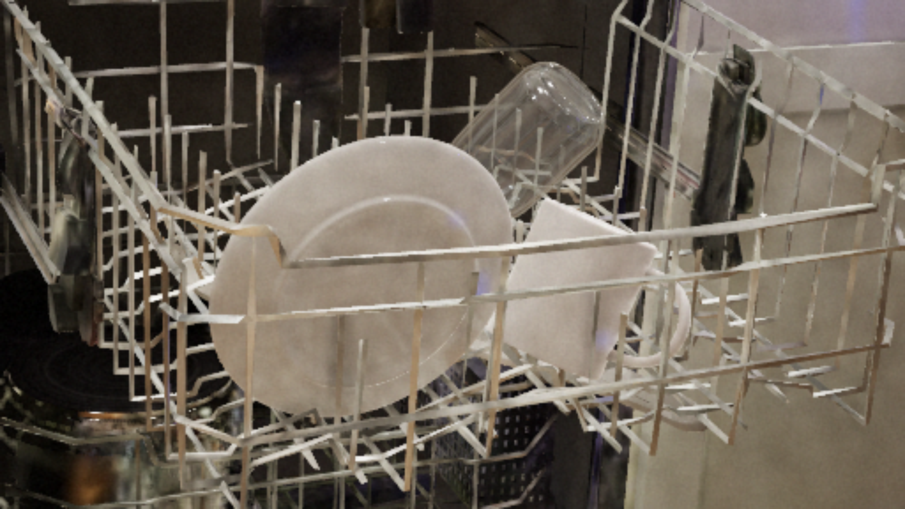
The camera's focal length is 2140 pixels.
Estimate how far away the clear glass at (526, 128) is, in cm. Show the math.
True size ≈ 7.5 cm
Edges: (496, 96), (568, 172)
Size in the image = √((568 - 496)² + (172 - 96)²) = 105 px
Distance from the camera = focal length · true size / size in the image = 2140 · 7.5 / 105 = 152.9 cm
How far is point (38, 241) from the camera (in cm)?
149.3
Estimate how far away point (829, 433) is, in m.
1.984
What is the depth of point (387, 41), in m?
2.323
